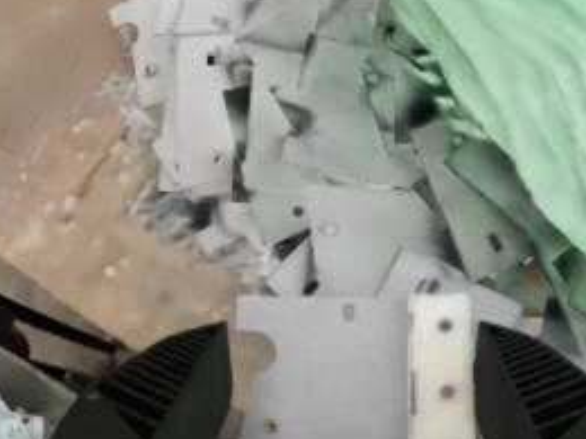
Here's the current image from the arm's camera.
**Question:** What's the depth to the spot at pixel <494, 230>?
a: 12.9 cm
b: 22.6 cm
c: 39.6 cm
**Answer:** b

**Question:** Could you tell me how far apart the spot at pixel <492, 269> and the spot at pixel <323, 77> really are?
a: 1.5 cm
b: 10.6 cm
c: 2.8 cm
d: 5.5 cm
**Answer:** b

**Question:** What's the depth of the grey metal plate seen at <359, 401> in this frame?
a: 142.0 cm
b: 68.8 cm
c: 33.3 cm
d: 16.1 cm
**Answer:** d

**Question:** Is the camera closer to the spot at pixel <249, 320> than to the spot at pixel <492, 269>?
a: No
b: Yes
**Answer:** b

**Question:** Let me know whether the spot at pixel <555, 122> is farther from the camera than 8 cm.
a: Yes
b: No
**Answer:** a

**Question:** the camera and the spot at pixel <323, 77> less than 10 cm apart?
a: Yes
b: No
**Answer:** b

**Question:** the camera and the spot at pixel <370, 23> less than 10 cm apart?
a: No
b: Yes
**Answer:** a

